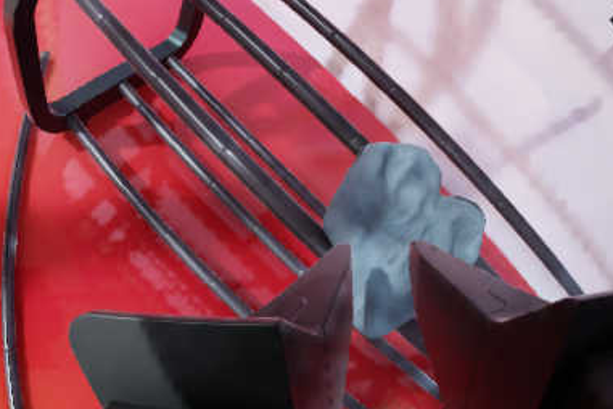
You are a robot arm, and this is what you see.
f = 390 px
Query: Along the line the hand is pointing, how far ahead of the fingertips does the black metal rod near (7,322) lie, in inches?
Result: 2.0 inches.
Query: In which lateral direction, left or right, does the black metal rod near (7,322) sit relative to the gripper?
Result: Left.
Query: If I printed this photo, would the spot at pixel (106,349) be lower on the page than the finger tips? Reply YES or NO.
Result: YES.
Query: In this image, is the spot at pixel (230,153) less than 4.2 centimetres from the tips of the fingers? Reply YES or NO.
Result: NO.
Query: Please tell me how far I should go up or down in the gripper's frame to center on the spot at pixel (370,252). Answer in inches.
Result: Down by 0.6 inches.
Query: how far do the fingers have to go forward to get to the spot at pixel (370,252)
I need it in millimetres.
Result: 35 millimetres.
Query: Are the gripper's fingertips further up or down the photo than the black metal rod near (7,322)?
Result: Up.
